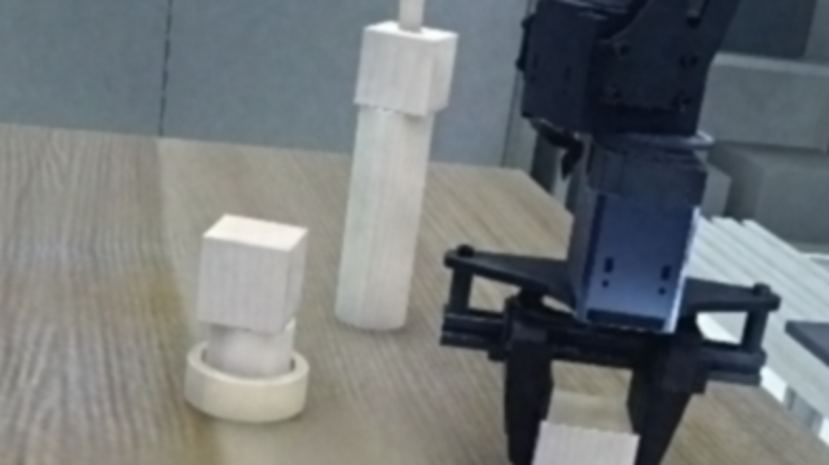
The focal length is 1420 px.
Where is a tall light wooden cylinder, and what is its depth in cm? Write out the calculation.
Location: (382, 252)
Endpoints: (369, 328), (396, 111)
Size in pixels = √((396 - 369)² + (328 - 111)²) = 219 px
Real size ≈ 8.9 cm
Distance = focal length × real size / size in pixels = 1420 × 8.9 / 219 = 57.7 cm
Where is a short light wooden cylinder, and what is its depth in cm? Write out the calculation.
Location: (245, 361)
Endpoints: (207, 353), (292, 346)
Size in pixels = √((292 - 207)² + (353 - 346)²) = 85 px
Real size ≈ 2.9 cm
Distance = focal length × real size / size in pixels = 1420 × 2.9 / 85 = 48.4 cm
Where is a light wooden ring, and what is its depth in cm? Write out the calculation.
Location: (233, 388)
Endpoints: (186, 378), (305, 389)
Size in pixels = √((305 - 186)² + (389 - 378)²) = 120 px
Real size ≈ 4.0 cm
Distance = focal length × real size / size in pixels = 1420 × 4.0 / 120 = 47.3 cm
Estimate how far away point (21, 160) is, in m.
0.751
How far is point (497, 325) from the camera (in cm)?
43.1
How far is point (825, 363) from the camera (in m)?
0.603
